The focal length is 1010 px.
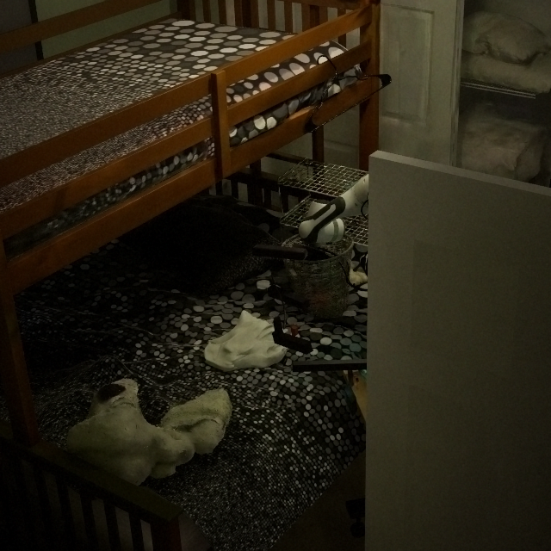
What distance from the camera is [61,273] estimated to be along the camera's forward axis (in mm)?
4274

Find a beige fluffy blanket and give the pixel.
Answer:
[95, 441]

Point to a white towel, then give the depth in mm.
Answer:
[227, 355], 3558 mm

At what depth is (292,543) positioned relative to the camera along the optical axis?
3920mm

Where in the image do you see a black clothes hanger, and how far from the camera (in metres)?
(385,78), 3.939 metres

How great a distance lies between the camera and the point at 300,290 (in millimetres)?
3862

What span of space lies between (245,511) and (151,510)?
44.9 cm

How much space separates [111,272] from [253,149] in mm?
1000

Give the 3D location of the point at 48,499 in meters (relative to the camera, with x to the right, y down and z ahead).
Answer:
(-0.705, 0.697, 3.130)

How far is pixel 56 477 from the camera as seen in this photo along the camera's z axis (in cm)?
302.6

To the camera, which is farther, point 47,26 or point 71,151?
point 47,26

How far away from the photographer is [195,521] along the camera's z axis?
3.001 m

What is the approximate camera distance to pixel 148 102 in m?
3.100

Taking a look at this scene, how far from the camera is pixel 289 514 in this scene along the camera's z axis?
3.213 meters

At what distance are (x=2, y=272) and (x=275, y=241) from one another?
5.559ft

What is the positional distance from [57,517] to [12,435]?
338mm

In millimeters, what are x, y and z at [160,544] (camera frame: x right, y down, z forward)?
(-321, 751, 2812)

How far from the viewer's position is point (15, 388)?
2.919 metres

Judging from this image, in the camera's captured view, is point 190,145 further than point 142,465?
Yes

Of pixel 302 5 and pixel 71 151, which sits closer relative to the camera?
pixel 71 151
